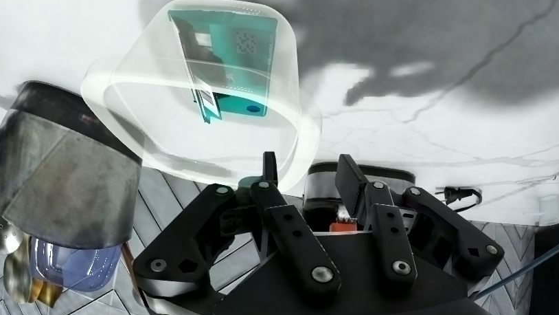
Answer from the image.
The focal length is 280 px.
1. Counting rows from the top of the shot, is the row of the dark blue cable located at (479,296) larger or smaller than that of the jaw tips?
The row number is larger for the dark blue cable located at (479,296).
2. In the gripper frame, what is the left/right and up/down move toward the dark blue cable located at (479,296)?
About 0.30 m to the right and 0.24 m down.
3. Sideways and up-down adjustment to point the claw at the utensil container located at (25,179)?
Roughly 0.26 m to the left and 0.04 m down.
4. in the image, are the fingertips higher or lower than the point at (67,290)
The fingertips are higher in the image.
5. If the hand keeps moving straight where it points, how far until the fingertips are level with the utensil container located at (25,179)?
Approximately 0.03 m.
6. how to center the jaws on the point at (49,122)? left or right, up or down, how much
You'd go 0.25 m to the left and 0.01 m up.
